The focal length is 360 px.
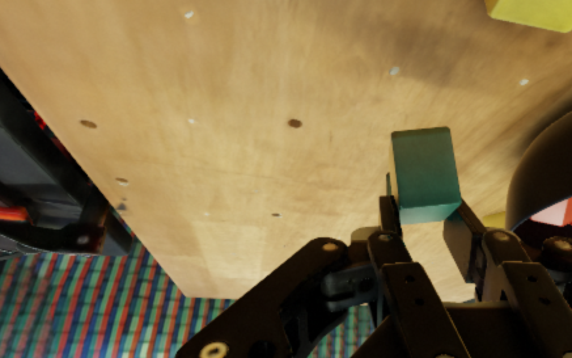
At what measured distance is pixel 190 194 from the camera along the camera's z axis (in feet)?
1.17

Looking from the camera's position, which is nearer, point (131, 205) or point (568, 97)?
point (568, 97)

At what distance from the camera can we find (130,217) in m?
0.42

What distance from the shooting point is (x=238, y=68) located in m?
0.20

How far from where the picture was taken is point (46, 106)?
0.851ft

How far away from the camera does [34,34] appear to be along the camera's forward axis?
206 mm

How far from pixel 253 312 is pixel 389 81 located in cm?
14.8

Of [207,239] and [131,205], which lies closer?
[131,205]

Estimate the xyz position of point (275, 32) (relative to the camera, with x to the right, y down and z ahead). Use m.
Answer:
(-0.002, -0.068, 0.177)

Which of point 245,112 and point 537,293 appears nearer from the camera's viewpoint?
point 537,293

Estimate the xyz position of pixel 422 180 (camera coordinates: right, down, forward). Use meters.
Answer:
(0.054, 0.001, 0.134)

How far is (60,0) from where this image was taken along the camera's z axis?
18.5 centimetres

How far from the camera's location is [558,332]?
6.4 cm

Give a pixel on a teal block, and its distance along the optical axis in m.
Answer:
(426, 177), 0.134 m

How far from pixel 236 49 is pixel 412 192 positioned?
115 mm

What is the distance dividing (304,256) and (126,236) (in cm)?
47.1

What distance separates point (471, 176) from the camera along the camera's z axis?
268 millimetres

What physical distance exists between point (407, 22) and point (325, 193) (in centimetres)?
18.7
